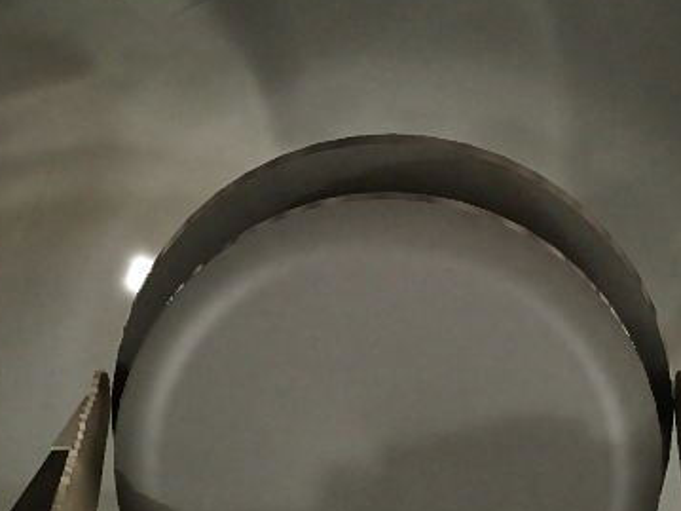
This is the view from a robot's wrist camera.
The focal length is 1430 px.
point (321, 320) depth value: 0.125 m
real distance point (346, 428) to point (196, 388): 0.014 m
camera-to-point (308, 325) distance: 0.125 m
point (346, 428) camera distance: 0.128 m
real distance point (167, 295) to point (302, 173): 0.018 m
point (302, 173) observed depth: 0.136 m
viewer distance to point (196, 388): 0.127 m
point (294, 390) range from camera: 0.127 m
